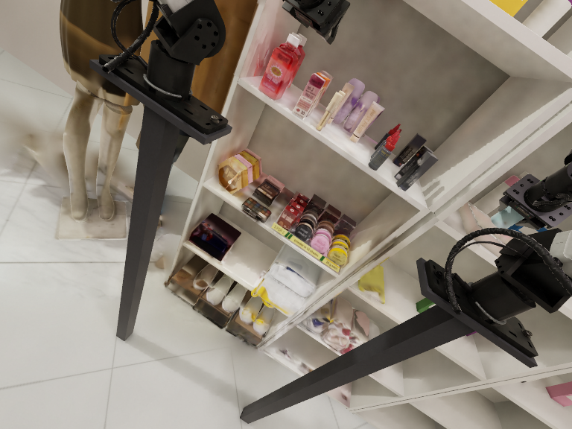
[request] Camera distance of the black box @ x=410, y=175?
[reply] 632mm.
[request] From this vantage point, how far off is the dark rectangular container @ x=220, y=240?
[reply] The camera is 1065mm from the dark rectangular container @ x=220, y=240.
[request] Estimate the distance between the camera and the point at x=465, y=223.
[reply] Roughly 699mm from the viewpoint.
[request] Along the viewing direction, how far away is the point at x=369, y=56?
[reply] Estimated at 776mm.
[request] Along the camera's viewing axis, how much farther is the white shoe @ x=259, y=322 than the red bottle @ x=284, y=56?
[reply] The white shoe @ x=259, y=322 sits 609mm further back.
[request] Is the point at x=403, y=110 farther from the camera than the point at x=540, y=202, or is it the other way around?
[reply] The point at x=403, y=110 is further.
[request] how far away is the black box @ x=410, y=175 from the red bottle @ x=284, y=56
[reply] Close to 434mm.
